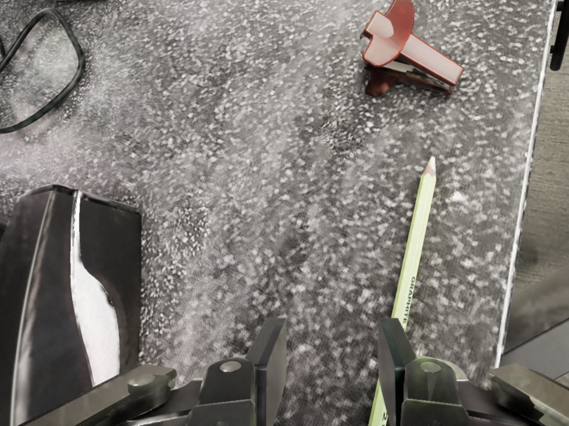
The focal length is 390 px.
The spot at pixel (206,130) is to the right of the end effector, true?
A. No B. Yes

A.

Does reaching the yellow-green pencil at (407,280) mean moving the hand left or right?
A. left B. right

B.

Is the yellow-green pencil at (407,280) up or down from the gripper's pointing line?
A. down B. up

B.

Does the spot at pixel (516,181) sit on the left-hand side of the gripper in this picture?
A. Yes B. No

B.

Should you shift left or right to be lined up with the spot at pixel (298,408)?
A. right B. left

B.

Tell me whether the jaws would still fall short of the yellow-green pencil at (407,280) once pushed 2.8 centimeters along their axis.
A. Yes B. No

A.

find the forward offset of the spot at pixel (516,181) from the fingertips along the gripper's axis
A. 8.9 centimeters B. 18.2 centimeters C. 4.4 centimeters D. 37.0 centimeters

C.

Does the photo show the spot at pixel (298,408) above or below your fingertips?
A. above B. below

B.

